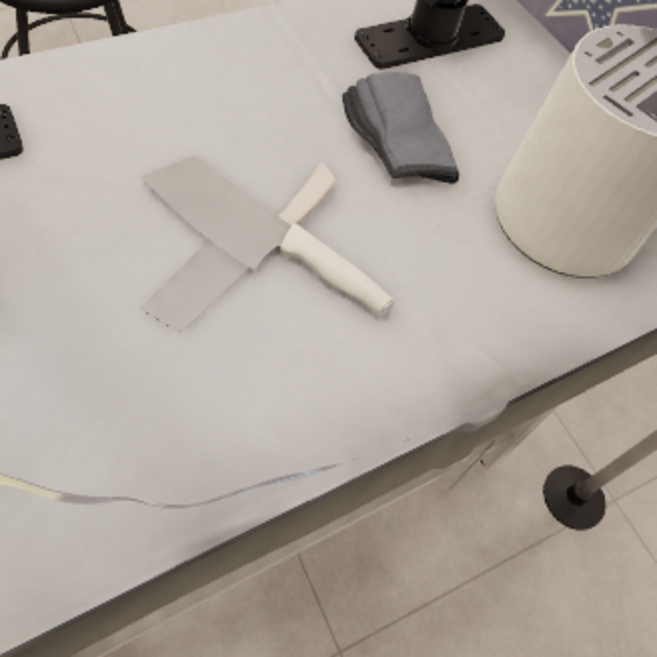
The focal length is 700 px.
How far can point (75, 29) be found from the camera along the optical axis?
1.85m

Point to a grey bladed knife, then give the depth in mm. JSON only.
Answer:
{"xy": [215, 277], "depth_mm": 660}

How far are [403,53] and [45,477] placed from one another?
0.63 meters

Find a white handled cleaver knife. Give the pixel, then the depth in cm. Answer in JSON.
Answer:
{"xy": [207, 199], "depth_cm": 69.4}

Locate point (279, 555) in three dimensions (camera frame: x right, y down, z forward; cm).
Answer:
(-7.6, 33.1, 111.0)

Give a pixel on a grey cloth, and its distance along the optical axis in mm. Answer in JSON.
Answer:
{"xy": [403, 149], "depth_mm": 744}

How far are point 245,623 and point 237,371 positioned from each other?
2.454 feet

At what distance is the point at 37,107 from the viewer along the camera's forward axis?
0.74m

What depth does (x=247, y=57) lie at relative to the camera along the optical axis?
0.82 metres

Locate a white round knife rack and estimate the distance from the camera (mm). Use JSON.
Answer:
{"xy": [609, 143], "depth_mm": 572}

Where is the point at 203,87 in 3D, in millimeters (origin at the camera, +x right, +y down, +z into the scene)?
(-147, -286, 784)

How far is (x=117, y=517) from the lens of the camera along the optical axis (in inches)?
21.77

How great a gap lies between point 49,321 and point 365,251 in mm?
305

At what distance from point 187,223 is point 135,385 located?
17.7 cm

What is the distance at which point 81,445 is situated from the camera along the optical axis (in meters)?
0.57

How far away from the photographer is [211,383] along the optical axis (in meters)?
0.61

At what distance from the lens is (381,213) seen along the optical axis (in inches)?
28.73

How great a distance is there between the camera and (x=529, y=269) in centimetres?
72.1
